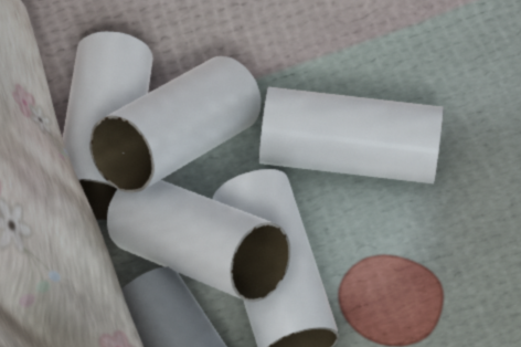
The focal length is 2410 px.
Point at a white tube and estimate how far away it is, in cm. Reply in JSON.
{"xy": [177, 222], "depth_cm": 126.4}
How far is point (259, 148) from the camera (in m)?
1.322
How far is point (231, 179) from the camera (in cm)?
130.0
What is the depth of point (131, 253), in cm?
132.9
